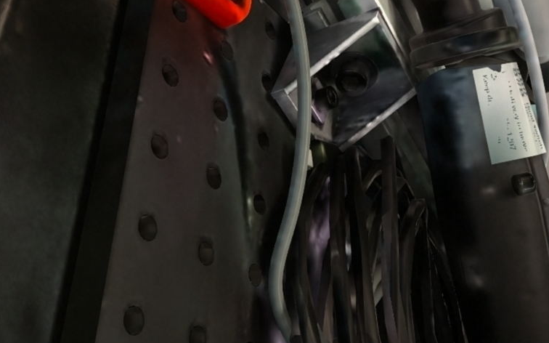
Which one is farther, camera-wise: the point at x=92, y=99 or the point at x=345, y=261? the point at x=345, y=261
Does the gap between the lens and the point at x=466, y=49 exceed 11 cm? yes
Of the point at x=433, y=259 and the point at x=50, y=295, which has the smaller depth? the point at x=50, y=295
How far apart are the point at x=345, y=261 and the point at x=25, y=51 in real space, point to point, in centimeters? about 12.0 cm
